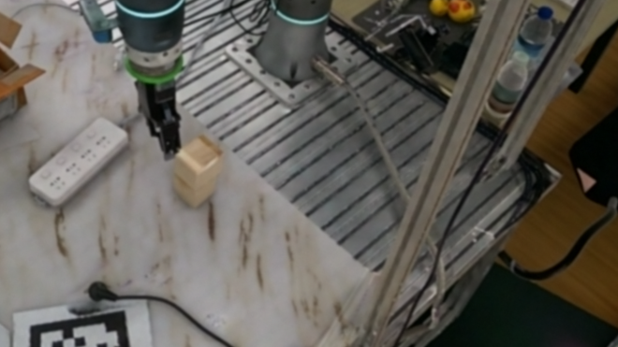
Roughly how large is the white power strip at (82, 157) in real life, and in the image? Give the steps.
Real span ≈ 24.4 cm
Opposite edges: (35, 201), (126, 119)
Span in the image = √((126 − 35)² + (201 − 119)²) = 122 px
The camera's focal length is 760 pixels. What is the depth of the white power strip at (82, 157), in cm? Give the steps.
Distance = focal length × real span / span in the image = 760 × 24.4 / 122 = 152.0 cm
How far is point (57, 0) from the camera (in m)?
1.798
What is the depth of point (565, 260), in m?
1.517
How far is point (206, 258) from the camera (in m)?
1.362
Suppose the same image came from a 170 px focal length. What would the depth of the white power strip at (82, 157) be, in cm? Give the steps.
Distance = focal length × real span / span in the image = 170 × 24.4 / 122 = 34.0 cm
